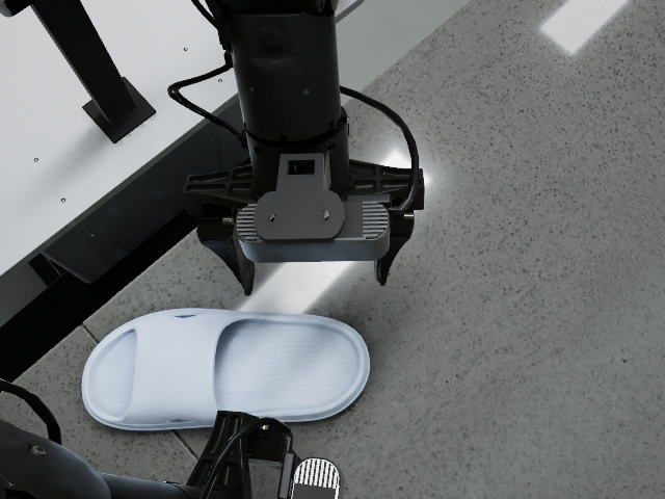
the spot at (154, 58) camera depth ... 0.756 m
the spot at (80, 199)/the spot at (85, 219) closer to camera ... the spot at (80, 199)
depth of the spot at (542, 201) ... 0.615 m
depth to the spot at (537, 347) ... 0.577 m
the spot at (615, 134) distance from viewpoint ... 0.635 m
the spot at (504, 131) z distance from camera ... 0.633 m
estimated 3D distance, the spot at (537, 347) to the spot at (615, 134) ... 0.228 m
